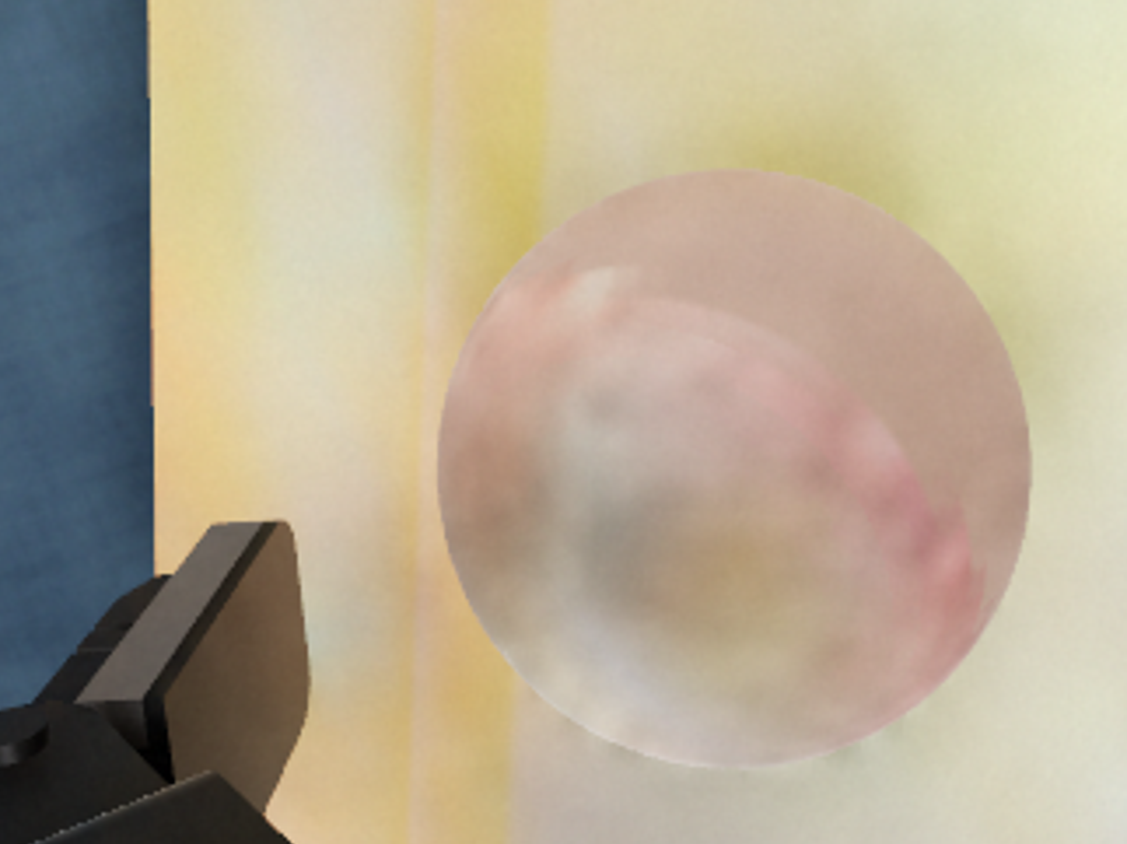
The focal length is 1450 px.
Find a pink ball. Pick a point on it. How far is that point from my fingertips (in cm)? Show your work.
Where the fingertips would meet: pixel (721, 563), depth ≈ 15.1 cm
Pink ball: pixel (806, 555), depth ≈ 12.6 cm
Forward = object depth − fingertip depth = 12.6 − 15.1 = -2.5 cm
Right of the fingertips ≈ 0.7 cm
Down from the fingertips ≈ -0.6 cm
Distance = √(forward² + right² + down²) = √((-2.5)² + 0.7² + (-0.6)²) = 2.7 cm
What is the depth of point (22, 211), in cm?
18.6
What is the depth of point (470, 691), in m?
0.20
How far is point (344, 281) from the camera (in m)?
0.18
